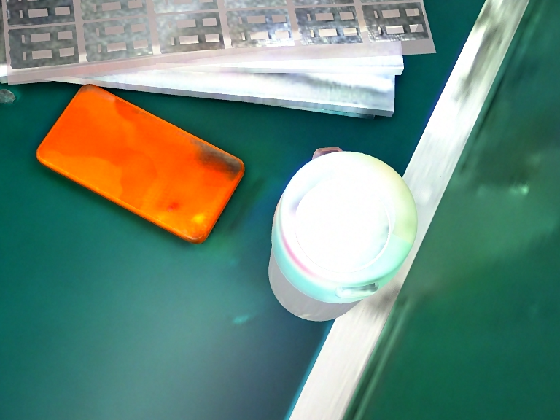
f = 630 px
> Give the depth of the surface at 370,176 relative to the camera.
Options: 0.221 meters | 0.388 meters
0.388 meters
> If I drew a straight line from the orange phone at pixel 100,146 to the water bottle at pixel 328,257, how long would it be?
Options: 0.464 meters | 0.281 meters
0.281 meters
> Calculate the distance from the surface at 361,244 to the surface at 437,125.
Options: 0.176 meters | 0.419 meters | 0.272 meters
0.272 meters
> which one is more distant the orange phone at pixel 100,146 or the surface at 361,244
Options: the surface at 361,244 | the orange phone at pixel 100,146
the orange phone at pixel 100,146
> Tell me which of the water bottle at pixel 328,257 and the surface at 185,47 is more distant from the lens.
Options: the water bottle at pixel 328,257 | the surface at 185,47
the surface at 185,47
